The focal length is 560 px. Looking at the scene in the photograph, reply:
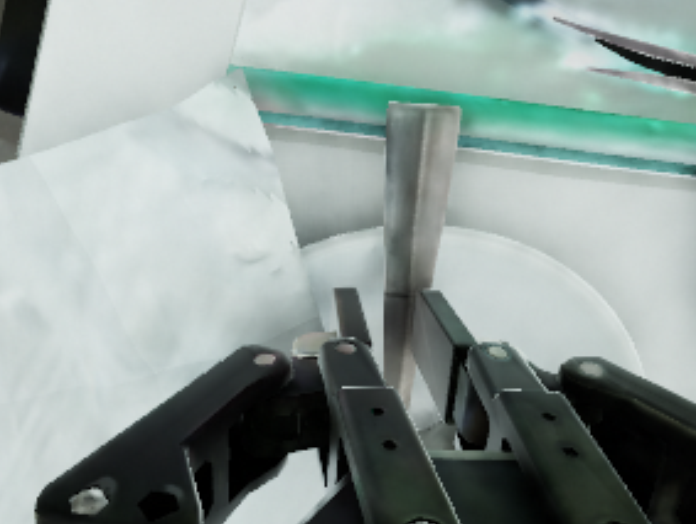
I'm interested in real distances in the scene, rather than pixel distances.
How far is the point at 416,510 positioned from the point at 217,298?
0.315 ft

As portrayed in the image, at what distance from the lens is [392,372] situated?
7.10 inches

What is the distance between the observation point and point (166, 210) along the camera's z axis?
14.9 centimetres

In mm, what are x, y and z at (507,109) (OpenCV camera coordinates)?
(48, -47, 178)

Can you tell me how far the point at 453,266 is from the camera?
0.180m

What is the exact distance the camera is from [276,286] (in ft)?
0.531

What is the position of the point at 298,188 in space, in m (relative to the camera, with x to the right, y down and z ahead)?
(-0.017, -0.024, 0.182)

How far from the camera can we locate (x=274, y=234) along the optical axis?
6.05 inches

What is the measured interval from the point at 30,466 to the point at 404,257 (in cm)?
14.6

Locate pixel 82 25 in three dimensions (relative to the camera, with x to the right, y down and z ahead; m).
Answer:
(-0.080, -0.071, 0.159)

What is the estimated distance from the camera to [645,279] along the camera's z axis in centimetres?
20.6

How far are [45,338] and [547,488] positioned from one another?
0.490 feet

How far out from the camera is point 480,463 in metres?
0.099

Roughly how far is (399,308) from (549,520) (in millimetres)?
94

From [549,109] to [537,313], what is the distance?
6.5 centimetres

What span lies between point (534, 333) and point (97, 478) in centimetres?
15.2

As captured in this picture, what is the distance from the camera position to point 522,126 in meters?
0.181

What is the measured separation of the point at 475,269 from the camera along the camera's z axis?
18.1cm
